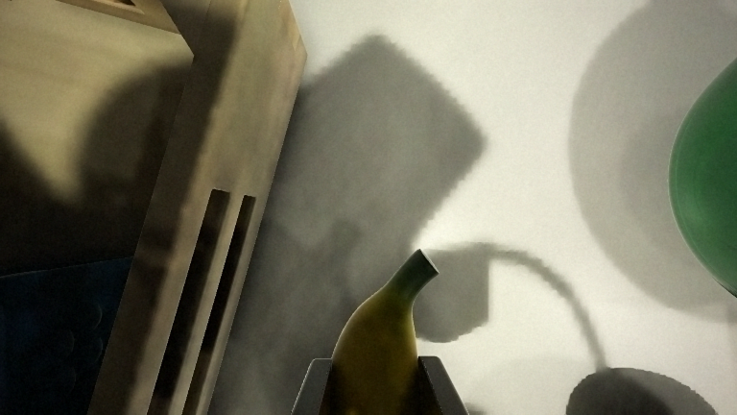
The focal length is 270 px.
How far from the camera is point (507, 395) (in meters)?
0.119

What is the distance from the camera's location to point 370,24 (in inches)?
4.88

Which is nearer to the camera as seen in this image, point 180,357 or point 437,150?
point 180,357

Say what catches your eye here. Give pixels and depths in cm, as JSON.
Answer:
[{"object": "yellow banana", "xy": [373, 338], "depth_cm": 7.9}]

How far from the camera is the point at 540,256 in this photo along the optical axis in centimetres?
12.2

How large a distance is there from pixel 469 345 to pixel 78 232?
0.559ft

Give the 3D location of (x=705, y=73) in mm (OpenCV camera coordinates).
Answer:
(156, -62, 127)

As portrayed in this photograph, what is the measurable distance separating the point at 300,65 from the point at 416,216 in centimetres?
8.1

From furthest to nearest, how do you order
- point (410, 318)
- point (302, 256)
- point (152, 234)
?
point (302, 256), point (410, 318), point (152, 234)

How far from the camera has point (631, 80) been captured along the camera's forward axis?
4.95 inches

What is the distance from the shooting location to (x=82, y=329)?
83mm

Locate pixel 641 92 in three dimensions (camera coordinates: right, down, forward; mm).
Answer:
(125, -53, 126)

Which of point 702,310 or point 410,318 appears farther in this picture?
point 702,310

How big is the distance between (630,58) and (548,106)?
0.045 m

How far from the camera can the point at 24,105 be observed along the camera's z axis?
113mm

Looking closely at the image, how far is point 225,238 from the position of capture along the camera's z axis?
0.090 m

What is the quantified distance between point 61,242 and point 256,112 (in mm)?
102

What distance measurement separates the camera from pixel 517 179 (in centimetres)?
12.3
